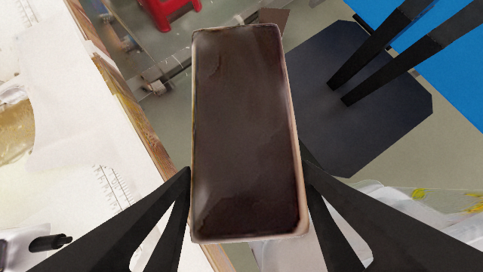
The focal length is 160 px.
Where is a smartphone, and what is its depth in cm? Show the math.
Location: (241, 165)
Opposite edges: (232, 25), (250, 240)
Apparent size = sqrt((250 - 232)^2 + (240 - 25)^2) = 216 px
Actual size: about 15.2 cm
Distance from the camera = focal length * actual size / apparent size = 160 * 15.2 / 216 = 11.3 cm
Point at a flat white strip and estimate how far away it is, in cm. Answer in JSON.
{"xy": [76, 109], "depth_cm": 18.1}
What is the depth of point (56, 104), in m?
0.183
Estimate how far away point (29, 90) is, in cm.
18.2
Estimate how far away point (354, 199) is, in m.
0.063
